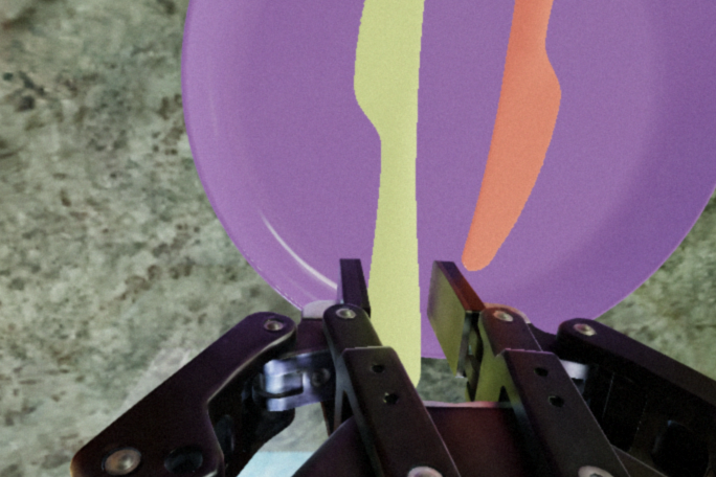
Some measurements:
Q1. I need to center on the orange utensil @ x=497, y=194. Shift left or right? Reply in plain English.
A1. The answer is right.

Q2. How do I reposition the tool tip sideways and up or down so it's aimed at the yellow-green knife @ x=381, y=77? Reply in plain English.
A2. Shift it 0.1 inches to the left and 2.7 inches up.

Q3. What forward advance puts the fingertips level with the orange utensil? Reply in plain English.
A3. 0.7 inches ahead.

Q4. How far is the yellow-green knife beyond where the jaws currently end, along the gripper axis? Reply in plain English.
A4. Roughly 0.8 inches ahead of the tips.

